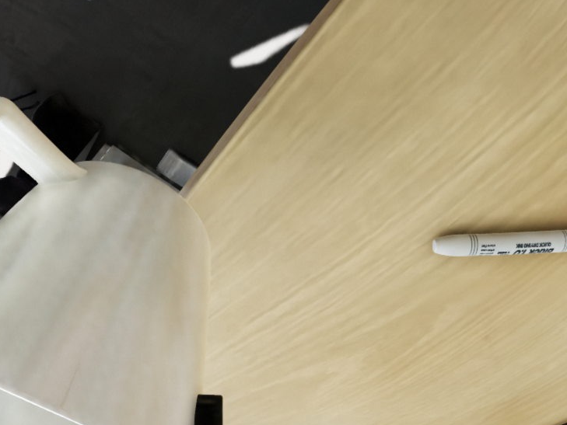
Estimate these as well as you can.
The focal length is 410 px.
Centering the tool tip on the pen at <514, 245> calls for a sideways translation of 0.154m right.
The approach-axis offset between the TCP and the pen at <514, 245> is 0.075m.
